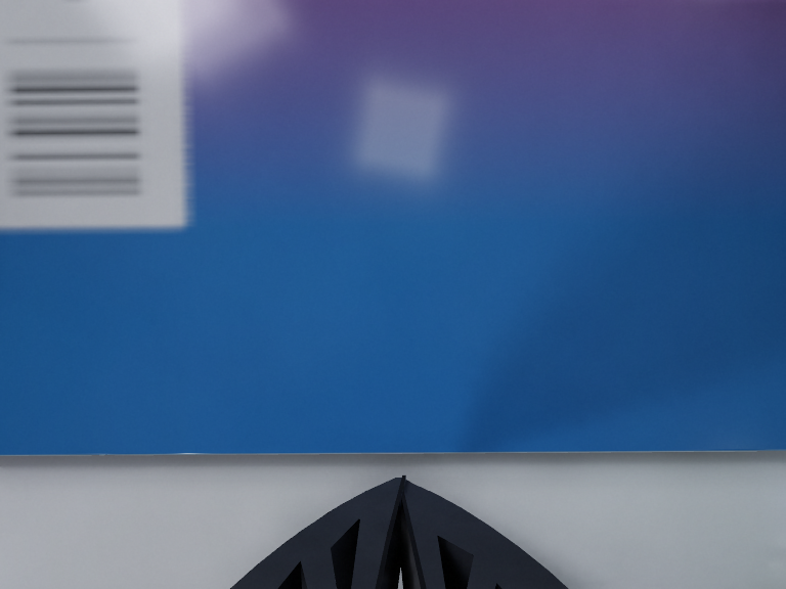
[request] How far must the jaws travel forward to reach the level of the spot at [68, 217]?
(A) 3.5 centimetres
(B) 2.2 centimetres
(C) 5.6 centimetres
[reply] B
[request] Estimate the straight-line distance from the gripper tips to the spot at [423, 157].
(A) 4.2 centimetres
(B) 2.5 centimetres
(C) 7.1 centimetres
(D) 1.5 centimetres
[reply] C
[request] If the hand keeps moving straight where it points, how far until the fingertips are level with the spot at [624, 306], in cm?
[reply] 1.7 centimetres.
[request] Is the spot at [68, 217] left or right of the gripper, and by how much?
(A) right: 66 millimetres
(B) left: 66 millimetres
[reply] B
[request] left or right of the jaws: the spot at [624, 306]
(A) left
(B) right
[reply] B
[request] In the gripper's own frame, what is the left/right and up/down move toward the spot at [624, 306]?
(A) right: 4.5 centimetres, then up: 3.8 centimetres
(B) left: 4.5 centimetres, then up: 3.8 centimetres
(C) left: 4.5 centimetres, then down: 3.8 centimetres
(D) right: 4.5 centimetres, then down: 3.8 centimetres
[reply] A
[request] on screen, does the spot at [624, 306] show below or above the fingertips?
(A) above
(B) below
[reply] A
